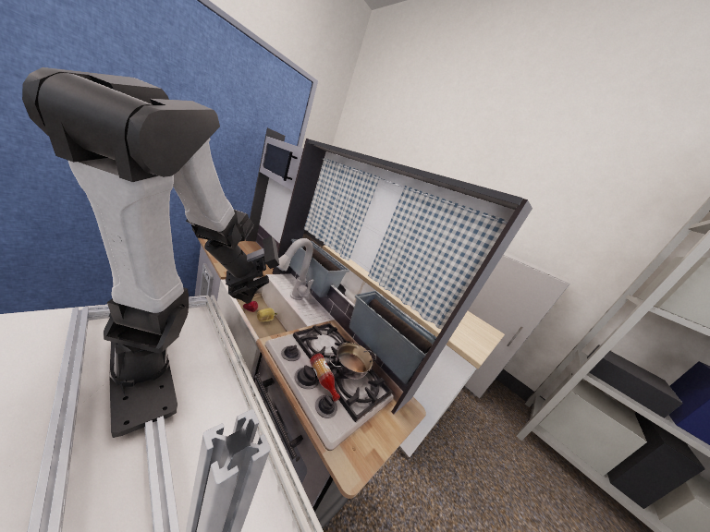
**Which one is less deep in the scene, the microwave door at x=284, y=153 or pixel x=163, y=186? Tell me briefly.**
Looks like pixel x=163, y=186.

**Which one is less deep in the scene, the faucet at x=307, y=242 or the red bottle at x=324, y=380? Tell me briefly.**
Looks like the red bottle.

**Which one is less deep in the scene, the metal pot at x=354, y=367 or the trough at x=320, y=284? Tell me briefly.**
Looks like the metal pot.

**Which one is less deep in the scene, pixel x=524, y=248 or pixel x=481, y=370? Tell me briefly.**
Looks like pixel x=481, y=370.

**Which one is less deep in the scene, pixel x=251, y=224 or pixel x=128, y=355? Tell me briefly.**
Looks like pixel x=128, y=355.

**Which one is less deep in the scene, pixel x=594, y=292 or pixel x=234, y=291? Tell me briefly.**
Looks like pixel x=234, y=291.

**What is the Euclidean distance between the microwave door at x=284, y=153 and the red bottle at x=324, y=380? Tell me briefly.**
I'd say 80.8 cm.

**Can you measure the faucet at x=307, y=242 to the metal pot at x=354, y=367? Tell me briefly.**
I get 39.7 cm.

